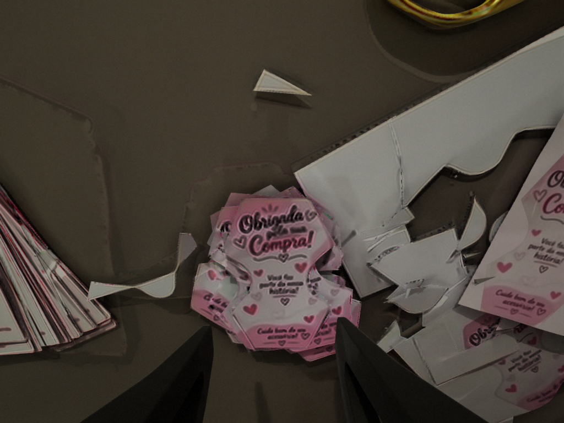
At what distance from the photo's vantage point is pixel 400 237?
147mm

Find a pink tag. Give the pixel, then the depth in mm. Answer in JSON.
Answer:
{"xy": [288, 245], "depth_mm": 133}

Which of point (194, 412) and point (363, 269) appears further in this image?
point (363, 269)

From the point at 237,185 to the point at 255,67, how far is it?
0.051 m

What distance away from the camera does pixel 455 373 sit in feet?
0.571

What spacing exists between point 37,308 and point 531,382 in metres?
0.283

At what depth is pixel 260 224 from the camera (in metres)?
0.128

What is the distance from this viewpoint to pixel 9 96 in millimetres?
123

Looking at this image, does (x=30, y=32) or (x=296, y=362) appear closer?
(x=30, y=32)

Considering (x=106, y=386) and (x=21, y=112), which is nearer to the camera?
(x=21, y=112)

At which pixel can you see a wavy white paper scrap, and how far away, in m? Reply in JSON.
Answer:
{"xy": [162, 286], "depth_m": 0.142}

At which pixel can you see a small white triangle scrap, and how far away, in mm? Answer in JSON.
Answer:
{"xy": [262, 84], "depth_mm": 122}

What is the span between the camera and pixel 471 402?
185mm

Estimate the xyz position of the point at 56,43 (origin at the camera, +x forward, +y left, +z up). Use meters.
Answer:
(0.117, 0.090, 0.067)

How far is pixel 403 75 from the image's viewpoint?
0.403 feet

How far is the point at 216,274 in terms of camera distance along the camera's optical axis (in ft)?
0.476

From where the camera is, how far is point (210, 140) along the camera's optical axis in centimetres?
13.1

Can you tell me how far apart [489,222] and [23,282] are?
23.6 centimetres

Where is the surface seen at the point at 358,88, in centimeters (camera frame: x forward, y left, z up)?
(12.5, -3.3, 5.2)

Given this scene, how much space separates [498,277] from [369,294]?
0.209 ft
